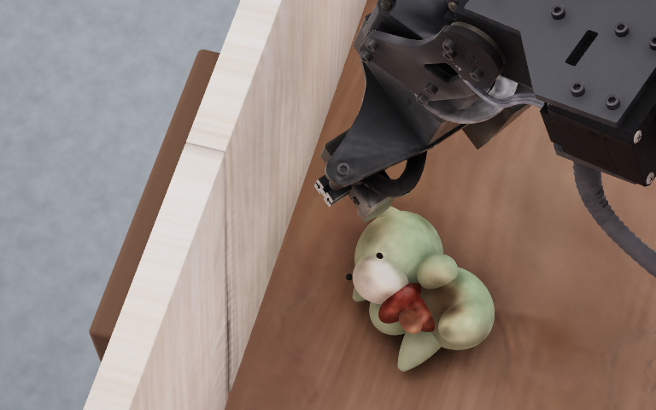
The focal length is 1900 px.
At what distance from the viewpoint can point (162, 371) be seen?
25.96 inches

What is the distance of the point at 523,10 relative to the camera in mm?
580

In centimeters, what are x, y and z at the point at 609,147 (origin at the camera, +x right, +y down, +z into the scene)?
(8.3, -1.7, 55.9)

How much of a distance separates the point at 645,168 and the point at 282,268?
0.269 m

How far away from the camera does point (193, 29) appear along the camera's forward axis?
68.42 inches

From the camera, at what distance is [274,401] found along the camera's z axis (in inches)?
30.50

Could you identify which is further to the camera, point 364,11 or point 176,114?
point 364,11

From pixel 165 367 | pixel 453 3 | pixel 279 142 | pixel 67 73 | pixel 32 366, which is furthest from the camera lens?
pixel 67 73

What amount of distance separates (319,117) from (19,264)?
85.5cm

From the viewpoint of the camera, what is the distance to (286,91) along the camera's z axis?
746 mm

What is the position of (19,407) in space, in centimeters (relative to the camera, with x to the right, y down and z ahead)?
(-25.5, 16.7, 157.0)

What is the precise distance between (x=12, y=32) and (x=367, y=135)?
43.20 inches

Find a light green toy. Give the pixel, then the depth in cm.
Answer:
[390,277], 76.3 cm

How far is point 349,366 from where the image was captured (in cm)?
78.0

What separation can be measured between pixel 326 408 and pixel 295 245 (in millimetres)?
76

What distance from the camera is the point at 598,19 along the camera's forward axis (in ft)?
1.869

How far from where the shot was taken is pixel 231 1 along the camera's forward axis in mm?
1750

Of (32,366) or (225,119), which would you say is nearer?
(225,119)
